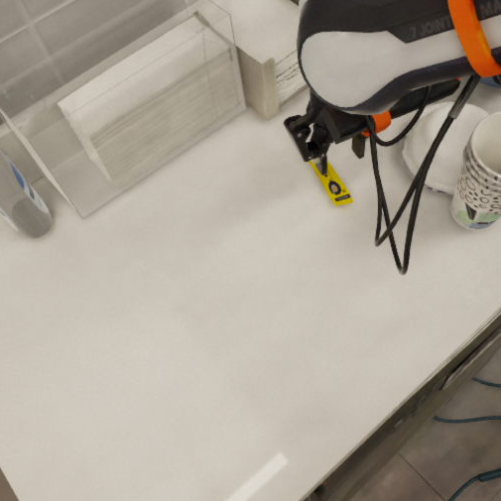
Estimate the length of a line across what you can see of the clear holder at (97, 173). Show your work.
Real size ≈ 31.5 cm
Edge pixels: (30, 158), (232, 22)
Size in pixels = √((232 − 30)² + (158 − 22)²) = 244 px
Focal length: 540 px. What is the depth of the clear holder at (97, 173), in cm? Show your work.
Distance = focal length × real size / size in pixels = 540 × 31.5 / 244 = 69.7 cm
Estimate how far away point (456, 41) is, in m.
0.327
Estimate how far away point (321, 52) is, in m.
0.392
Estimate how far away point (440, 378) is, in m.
0.681
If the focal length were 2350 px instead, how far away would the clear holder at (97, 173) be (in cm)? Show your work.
Distance = focal length × real size / size in pixels = 2350 × 31.5 / 244 = 303.4 cm
